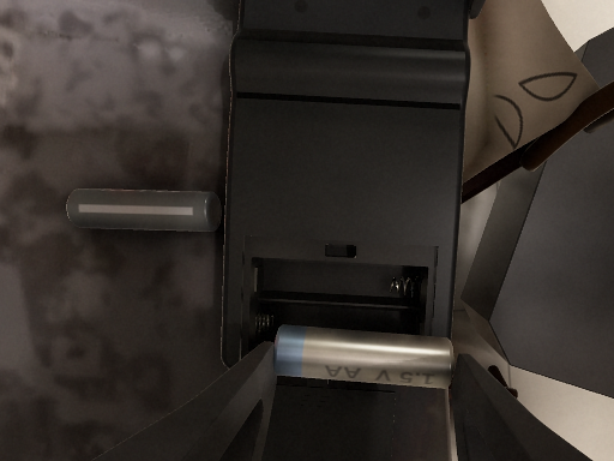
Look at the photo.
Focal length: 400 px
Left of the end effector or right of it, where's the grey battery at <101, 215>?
left
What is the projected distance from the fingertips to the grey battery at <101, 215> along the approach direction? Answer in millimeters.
41
